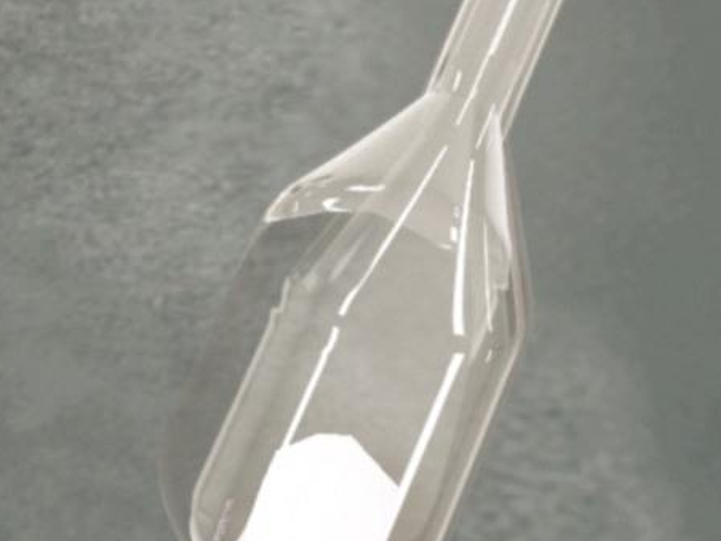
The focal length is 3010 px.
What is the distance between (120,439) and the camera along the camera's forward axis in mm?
387

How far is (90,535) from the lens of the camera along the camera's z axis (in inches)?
14.93

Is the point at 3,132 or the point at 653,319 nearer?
the point at 653,319

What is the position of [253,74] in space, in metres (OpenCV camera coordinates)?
(-0.015, -0.027, 0.419)

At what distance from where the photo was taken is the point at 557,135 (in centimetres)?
40.4

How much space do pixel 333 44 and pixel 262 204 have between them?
2.8 centimetres

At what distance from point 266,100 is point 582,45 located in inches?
1.74

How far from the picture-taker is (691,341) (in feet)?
1.253

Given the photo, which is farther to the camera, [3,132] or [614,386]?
[3,132]

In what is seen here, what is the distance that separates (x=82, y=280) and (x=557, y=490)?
0.240ft

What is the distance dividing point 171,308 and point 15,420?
0.084 ft

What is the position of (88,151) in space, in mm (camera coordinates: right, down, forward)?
(-38, -16, 415)

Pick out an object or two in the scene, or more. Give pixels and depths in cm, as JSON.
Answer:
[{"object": "clear narrow-necked vessel", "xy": [304, 394], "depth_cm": 38.4}]

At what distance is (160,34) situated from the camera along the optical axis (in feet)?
1.397

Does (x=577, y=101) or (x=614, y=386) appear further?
(x=577, y=101)

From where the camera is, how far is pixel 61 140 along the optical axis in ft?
1.370

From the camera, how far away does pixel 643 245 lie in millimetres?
392

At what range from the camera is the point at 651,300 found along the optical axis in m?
0.387
